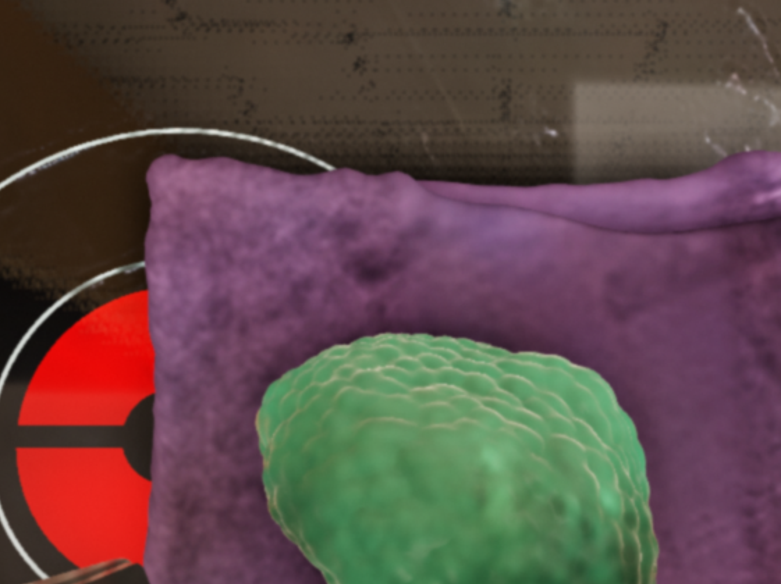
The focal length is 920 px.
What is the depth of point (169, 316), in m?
0.14
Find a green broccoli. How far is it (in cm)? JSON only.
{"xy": [513, 485], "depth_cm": 9.3}
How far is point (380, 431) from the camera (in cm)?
9.8
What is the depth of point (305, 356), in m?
0.14
